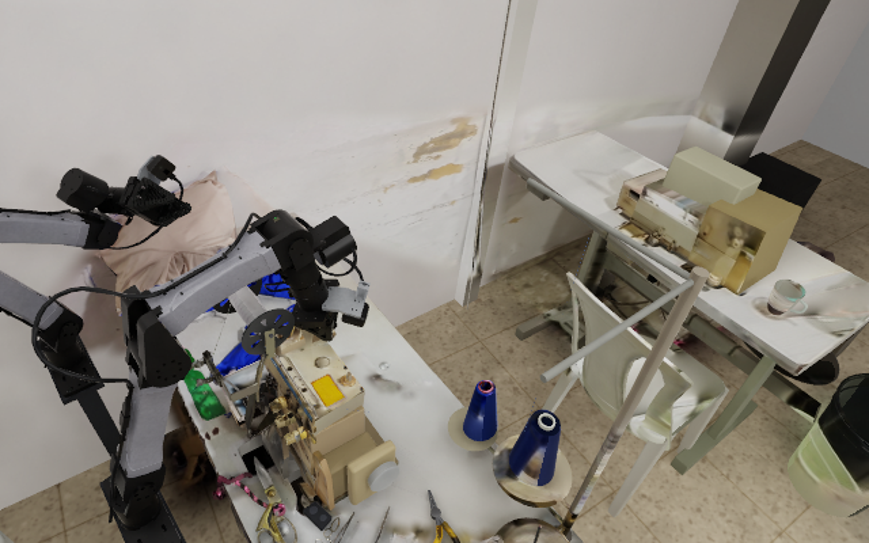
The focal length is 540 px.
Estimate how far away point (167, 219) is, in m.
1.11
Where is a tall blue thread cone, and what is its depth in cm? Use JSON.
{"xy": [538, 440], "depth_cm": 90.8}
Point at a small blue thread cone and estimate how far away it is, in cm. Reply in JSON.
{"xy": [482, 407], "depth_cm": 103.2}
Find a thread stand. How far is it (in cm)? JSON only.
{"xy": [542, 497], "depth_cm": 96.4}
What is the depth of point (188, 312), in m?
0.77
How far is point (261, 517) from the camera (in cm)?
97.6
